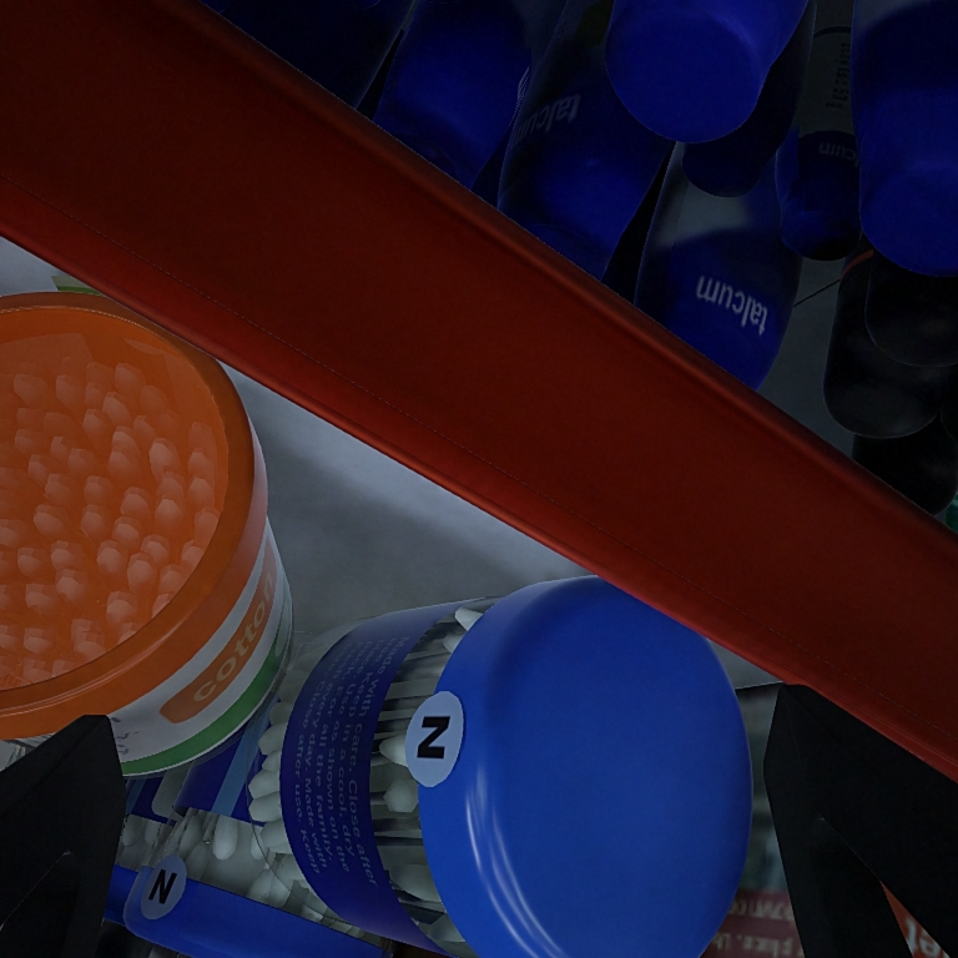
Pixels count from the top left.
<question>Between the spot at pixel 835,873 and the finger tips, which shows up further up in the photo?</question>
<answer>the finger tips</answer>
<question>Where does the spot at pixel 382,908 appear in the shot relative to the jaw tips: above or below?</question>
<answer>below</answer>
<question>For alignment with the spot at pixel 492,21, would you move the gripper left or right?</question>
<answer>right</answer>
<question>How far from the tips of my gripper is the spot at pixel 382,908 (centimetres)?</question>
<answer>7.7 centimetres</answer>
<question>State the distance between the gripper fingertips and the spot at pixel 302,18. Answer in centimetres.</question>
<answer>33.3 centimetres</answer>
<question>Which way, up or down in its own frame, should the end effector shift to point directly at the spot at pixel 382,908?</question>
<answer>down</answer>
